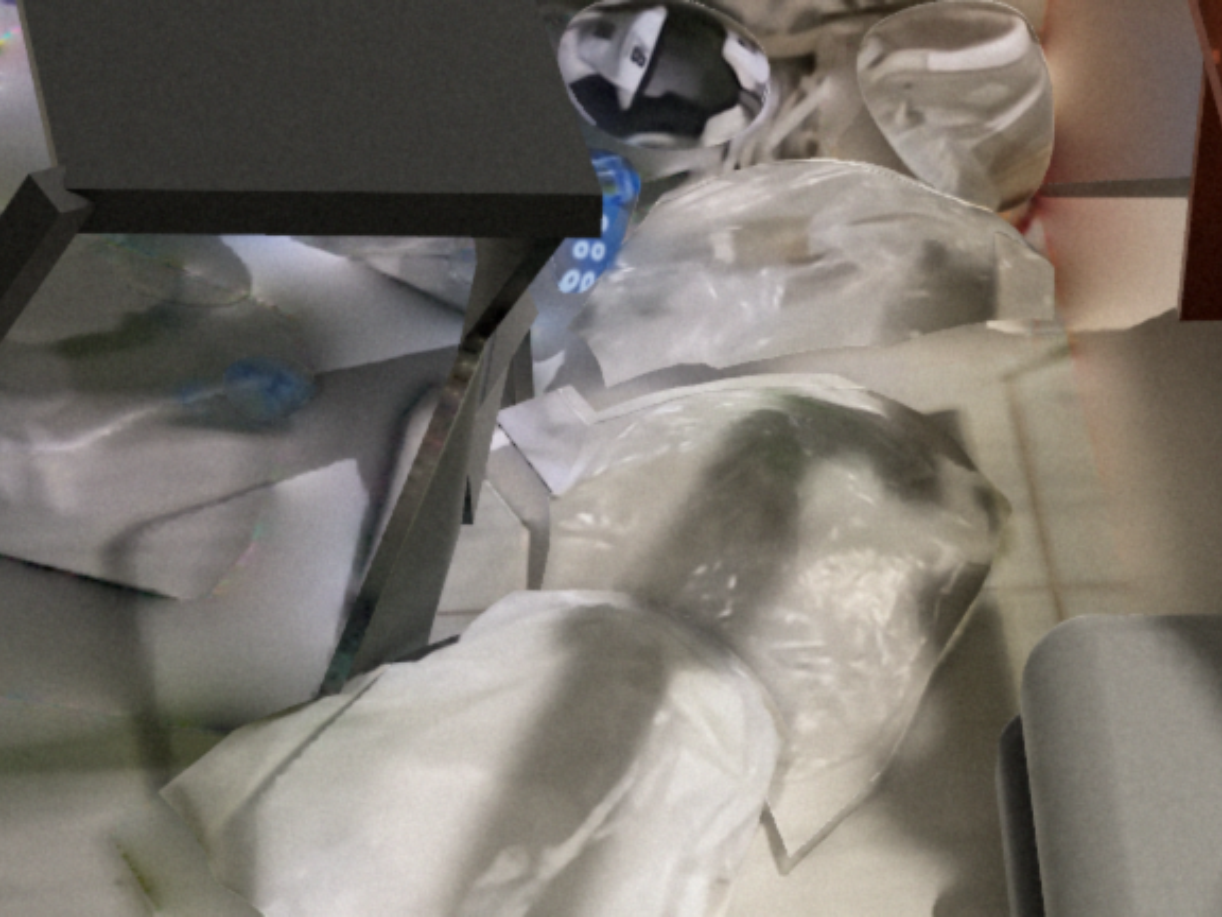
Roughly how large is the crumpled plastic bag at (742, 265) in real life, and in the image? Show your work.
Actual span ~ 26.8 cm
Endpoints: (596, 286), (1013, 228)
Span in the image = sqrt((1013 - 596)**2 + (286 - 228)**2) = 421 px
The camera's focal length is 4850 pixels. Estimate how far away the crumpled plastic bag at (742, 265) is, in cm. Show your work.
Depth = focal length * actual span / span in the image = 4850 * 26.8 / 421 = 308.7 cm
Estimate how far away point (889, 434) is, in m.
2.939
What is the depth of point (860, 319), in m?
2.990
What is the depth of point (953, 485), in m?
2.932
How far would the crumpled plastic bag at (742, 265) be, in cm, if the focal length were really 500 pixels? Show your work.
Depth = focal length * actual span / span in the image = 500 * 26.8 / 421 = 31.8 cm
